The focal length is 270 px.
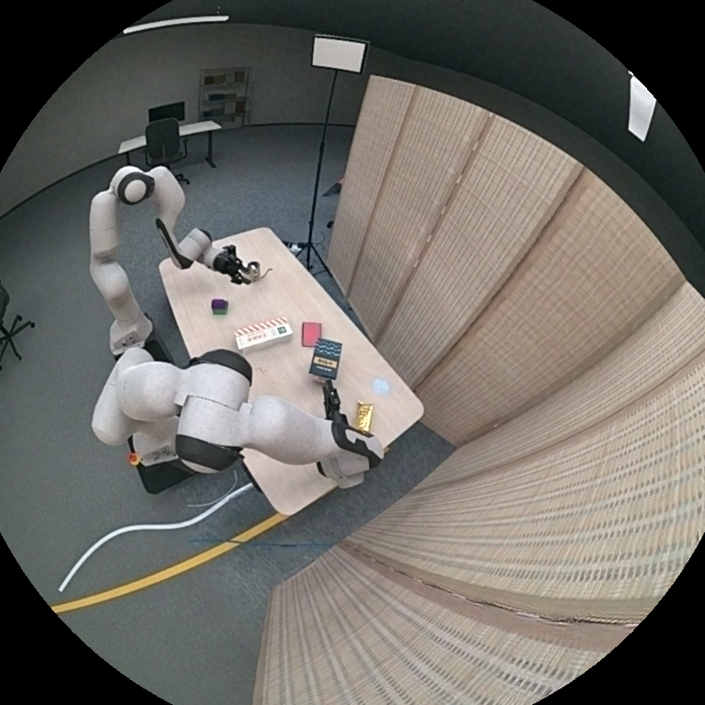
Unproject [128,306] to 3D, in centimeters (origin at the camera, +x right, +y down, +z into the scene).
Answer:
(-82.9, -17.1, 75.8)

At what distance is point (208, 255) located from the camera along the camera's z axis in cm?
93.9

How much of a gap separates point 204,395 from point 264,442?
0.121 meters

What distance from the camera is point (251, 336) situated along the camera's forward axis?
3.322 ft

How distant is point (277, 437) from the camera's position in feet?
1.316

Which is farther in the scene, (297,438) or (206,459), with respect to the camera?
(297,438)

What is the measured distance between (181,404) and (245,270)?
69.6cm

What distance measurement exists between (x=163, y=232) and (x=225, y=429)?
779 mm

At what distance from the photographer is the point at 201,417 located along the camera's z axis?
36.1 centimetres

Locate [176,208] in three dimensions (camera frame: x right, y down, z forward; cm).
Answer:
(-59.0, -48.2, 69.3)

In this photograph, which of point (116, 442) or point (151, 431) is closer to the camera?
point (116, 442)

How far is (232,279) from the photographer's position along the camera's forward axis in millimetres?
1009

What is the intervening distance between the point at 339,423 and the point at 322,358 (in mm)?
424

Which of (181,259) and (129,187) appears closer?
(129,187)

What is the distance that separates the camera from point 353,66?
2.642ft

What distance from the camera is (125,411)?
0.391 meters

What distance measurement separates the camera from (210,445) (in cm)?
35.1

